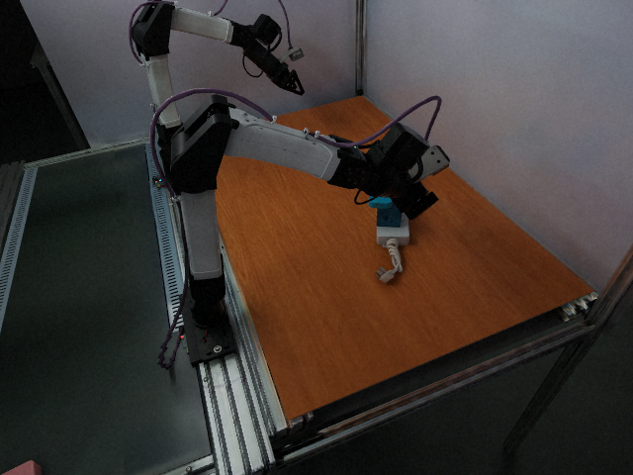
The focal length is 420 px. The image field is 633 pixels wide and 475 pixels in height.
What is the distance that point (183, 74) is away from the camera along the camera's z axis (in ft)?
4.71

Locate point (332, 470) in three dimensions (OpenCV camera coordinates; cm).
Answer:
(5.3, 75.8, 135.3)

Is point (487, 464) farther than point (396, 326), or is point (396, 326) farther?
point (487, 464)

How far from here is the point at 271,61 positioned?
4.116ft

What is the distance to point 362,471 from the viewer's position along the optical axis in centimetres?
134.5

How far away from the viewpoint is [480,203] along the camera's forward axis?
1.12 metres

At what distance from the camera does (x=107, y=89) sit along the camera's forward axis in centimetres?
138.2

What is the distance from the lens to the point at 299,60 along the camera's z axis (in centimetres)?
154.2

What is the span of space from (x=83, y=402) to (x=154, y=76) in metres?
0.79

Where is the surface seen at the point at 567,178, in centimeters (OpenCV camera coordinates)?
(53.4, -12.5, 88.2)

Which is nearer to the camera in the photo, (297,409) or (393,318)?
(297,409)

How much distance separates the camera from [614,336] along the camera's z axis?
1.65 meters

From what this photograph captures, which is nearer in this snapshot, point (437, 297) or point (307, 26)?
point (437, 297)

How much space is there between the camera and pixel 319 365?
31.17 inches

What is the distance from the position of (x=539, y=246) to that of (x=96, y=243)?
3.650ft

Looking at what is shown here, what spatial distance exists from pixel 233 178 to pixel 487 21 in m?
0.79

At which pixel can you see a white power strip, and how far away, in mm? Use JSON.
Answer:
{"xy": [387, 240], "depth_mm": 1011}

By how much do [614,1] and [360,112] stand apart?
915 mm
